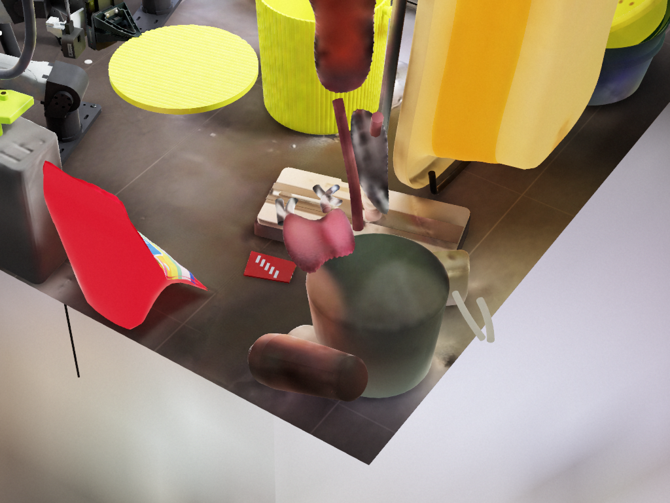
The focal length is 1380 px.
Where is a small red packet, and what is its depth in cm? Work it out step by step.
Pixel: (264, 265)
Edges: (247, 263), (292, 275)
Size in the image = sqrt((292 - 247)^2 + (275 - 263)^2) = 47 px
Physical size ≈ 8.3 cm
Distance from the camera = focal length * physical size / size in the image = 1380 * 8.3 / 47 = 243.7 cm
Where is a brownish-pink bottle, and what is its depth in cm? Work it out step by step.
Pixel: (266, 355)
Edges: (301, 393), (314, 342)
Size in the image = sqrt((314 - 301)^2 + (393 - 342)^2) = 53 px
Physical size ≈ 7.9 cm
Distance from the camera = focal length * physical size / size in the image = 1380 * 7.9 / 53 = 205.7 cm
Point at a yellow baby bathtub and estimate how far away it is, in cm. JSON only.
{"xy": [502, 74], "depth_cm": 223.5}
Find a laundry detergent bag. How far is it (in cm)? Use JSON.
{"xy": [102, 264], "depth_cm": 219.7}
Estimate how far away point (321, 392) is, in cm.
204.9
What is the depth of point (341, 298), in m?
2.095
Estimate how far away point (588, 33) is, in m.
2.302
